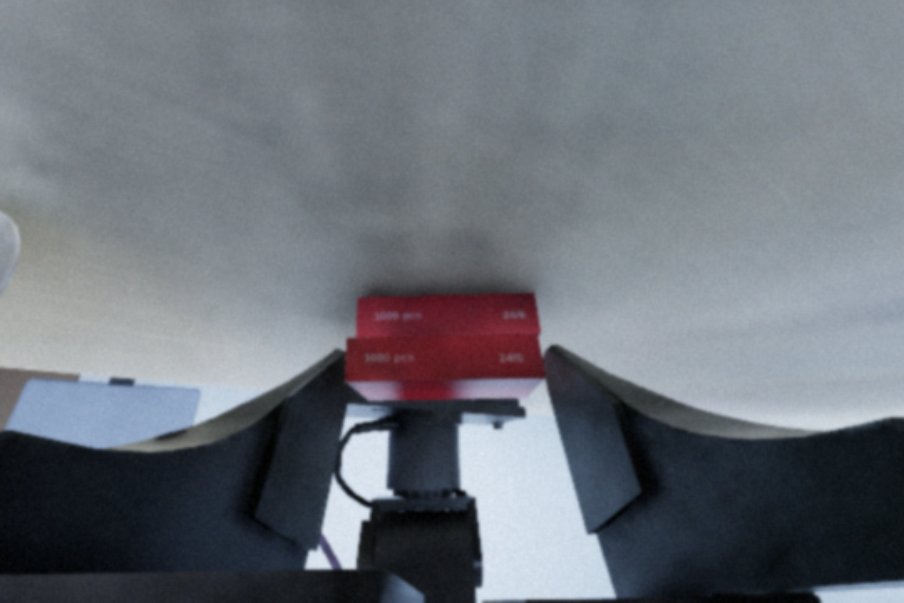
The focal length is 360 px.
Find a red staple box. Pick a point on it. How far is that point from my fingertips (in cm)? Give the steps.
Where the fingertips would meet: at (444, 346), depth ≈ 14.4 cm
Red staple box: at (394, 364), depth ≈ 12.8 cm
Forward = object depth − fingertip depth = 12.8 − 14.4 = -1.6 cm
Right of the fingertips ≈ -1.8 cm
Down from the fingertips ≈ 0.5 cm
Total distance = √(forward² + right² + down²) = √((-1.6)² + (-1.8)² + 0.5²) = 2.5 cm
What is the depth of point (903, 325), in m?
0.18
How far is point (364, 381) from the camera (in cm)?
12.6
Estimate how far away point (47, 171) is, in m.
0.08
